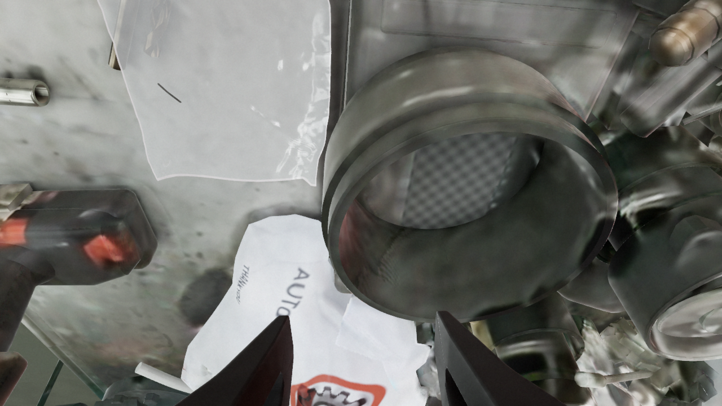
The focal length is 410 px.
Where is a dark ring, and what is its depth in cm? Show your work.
Pixel: (440, 87)
Edges: (322, 228), (598, 138)
Apparent size = sqrt((598 - 322)^2 + (228 - 138)^2) = 290 px
True size: about 10.9 cm
Distance = focal length * true size / apparent size = 410 * 10.9 / 290 = 15.4 cm
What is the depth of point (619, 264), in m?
0.216
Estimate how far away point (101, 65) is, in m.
0.232
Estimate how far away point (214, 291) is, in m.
0.366
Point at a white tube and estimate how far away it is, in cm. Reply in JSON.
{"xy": [165, 379], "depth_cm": 43.1}
